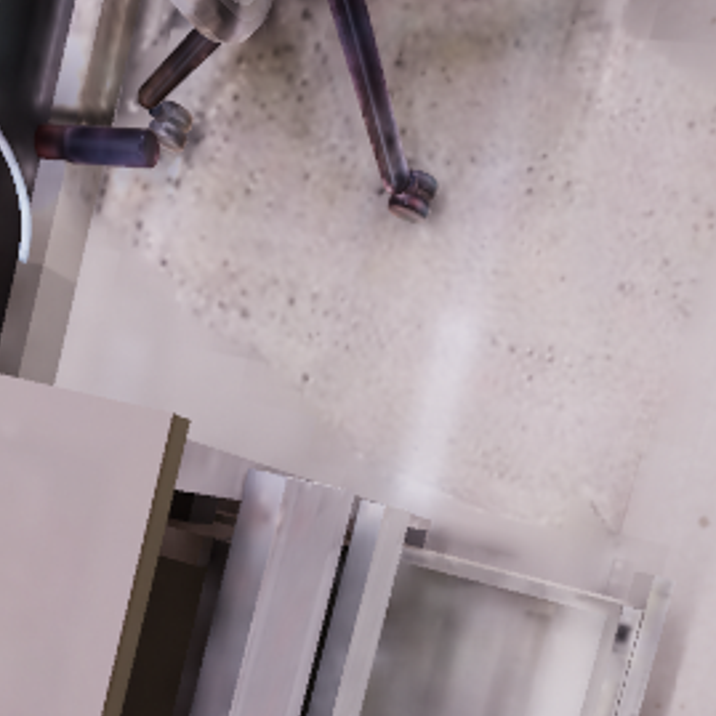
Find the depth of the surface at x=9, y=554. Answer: I'd estimate 247 mm.
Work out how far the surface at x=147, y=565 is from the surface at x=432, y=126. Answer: The distance is about 1056 mm.
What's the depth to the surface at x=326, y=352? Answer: Looks like 1170 mm.
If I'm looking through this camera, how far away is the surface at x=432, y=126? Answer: 1216 mm from the camera.
